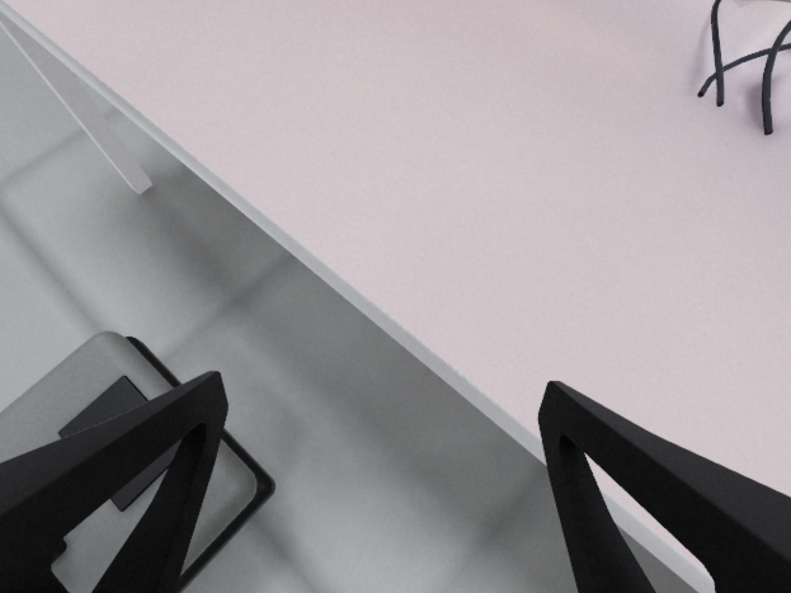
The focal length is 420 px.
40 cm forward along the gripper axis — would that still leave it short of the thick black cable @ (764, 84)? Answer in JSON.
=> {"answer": false}
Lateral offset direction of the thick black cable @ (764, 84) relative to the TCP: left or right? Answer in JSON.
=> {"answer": "right"}
